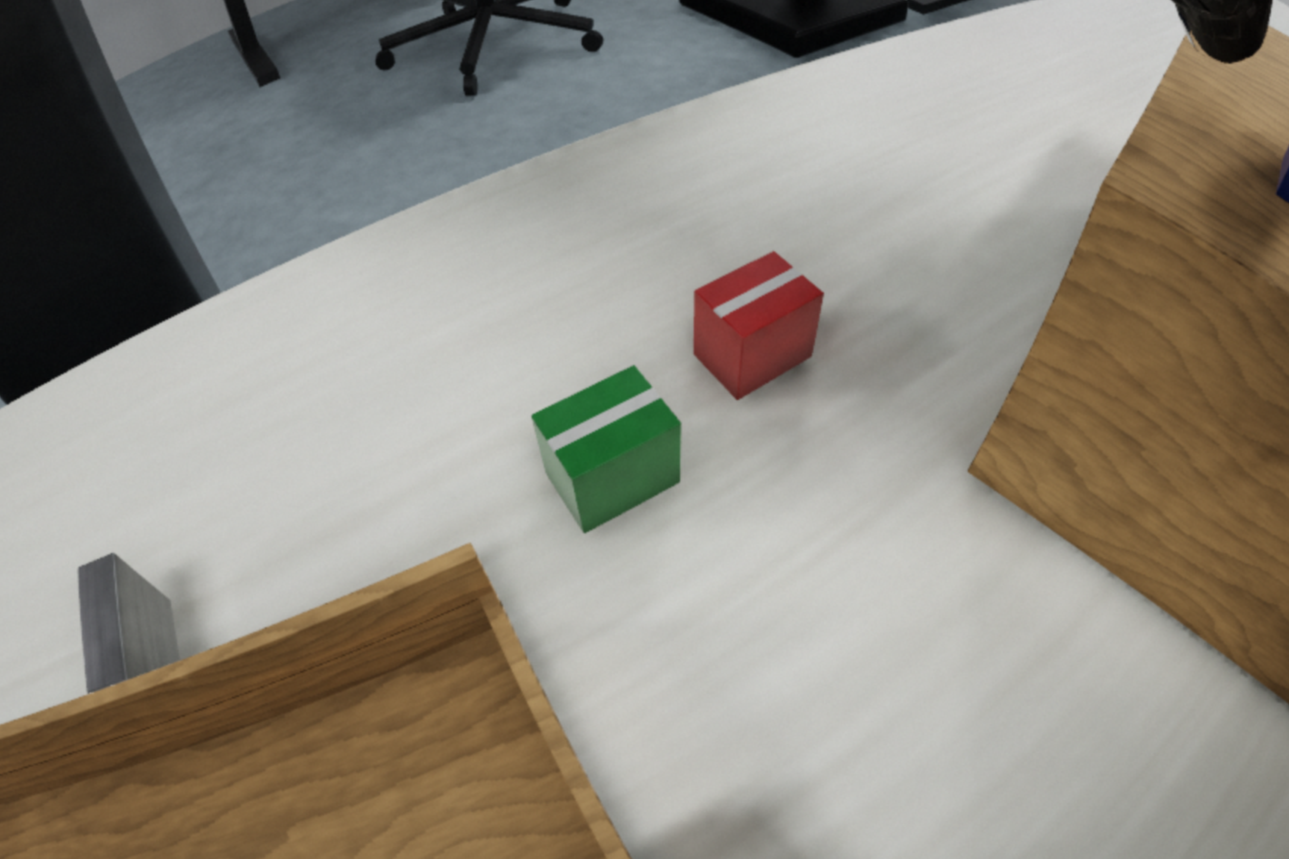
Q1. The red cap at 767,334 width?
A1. 3.4 centimeters

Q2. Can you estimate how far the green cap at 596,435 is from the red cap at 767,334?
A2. 4.6 centimeters

